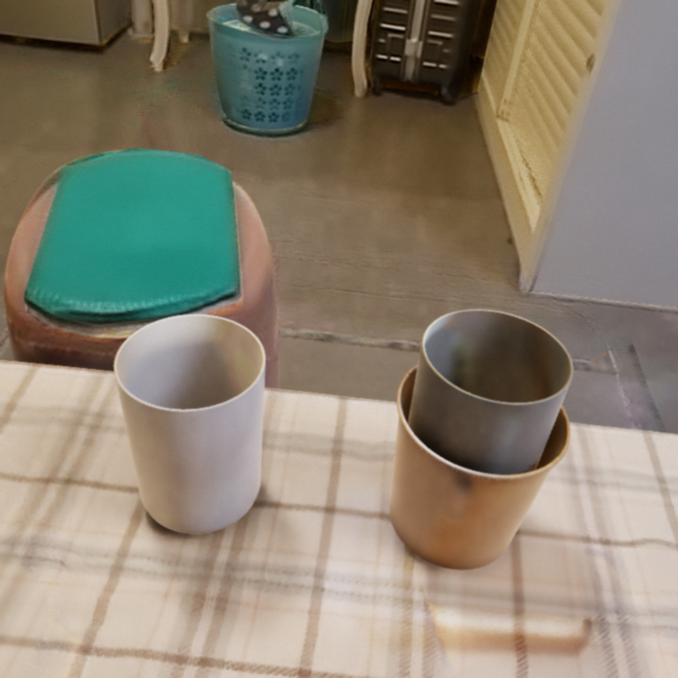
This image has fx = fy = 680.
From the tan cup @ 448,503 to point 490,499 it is 2cm.
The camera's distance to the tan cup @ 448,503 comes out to 34cm.
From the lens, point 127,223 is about 70cm away.
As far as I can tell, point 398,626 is 35cm from the camera.
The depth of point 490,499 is 33cm.
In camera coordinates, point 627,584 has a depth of 38cm.
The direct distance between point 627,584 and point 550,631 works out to 6cm.
